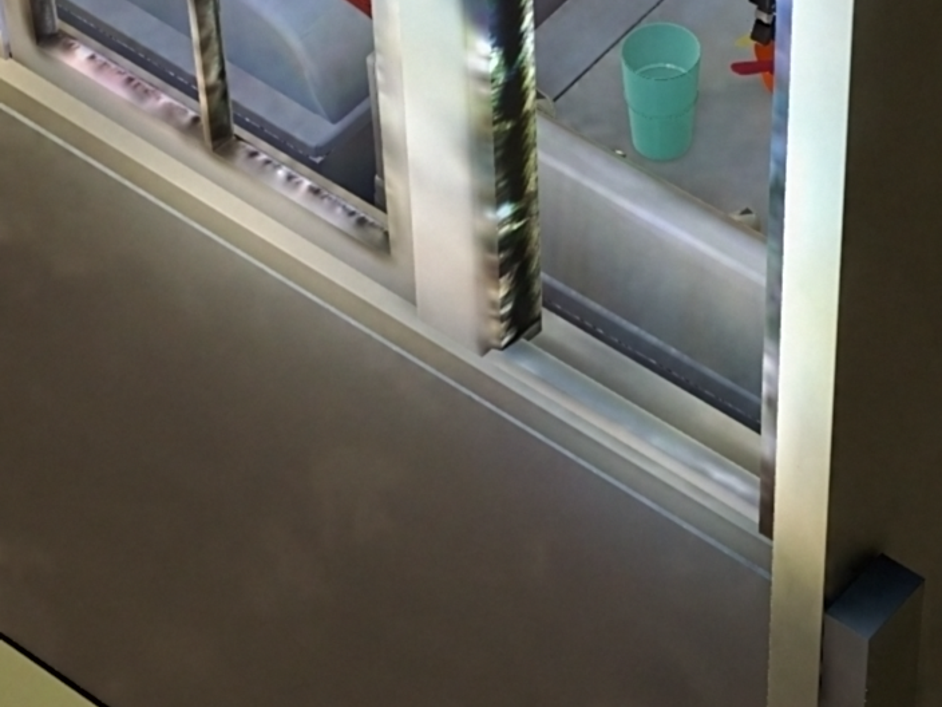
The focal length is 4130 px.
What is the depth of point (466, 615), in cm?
439.3
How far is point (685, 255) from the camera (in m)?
4.218
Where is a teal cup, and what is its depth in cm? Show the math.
Location: (668, 123)
Endpoints: (661, 23), (661, 160)
Span in the image = 160 - 23 = 137 px
True span ≈ 15.4 cm
Depth = focal length * true span / span in the image = 4130 * 15.4 / 137 = 464.2 cm
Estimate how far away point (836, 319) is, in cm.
362.9
